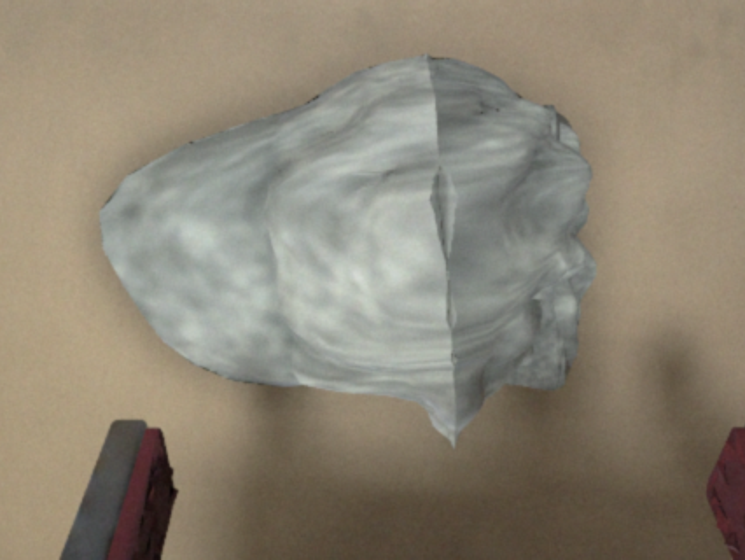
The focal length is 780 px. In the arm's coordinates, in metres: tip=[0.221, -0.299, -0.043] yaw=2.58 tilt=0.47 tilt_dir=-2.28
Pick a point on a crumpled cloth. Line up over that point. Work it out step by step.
Crumpled cloth: pixel (378, 228)
Spot straight below the gripper: (416, 394)
Gap right in the image: about -0.009 m
Gap up in the image: about 0.035 m
Image right, in the arm's axes = (cos(yaw), sin(yaw)) = (cos(2.58), sin(2.58)) = (-0.846, 0.533)
Image up, in the arm's axes = (-sin(yaw), cos(yaw)) = (-0.533, -0.846)
Move = gap right * image right + gap up * image up = -0.009 * (-0.846, 0.533) + 0.035 * (-0.533, -0.846) = (-0.011, -0.034) m
Target = tip + move = (0.221, -0.299) + (-0.011, -0.034) = (0.210, -0.333) m
Distance to move = sqrt((-0.011)^2 + (-0.034)^2) = 0.036 m
Lined up already (within 0.02 m)? 0.036 >= 0.02, so no
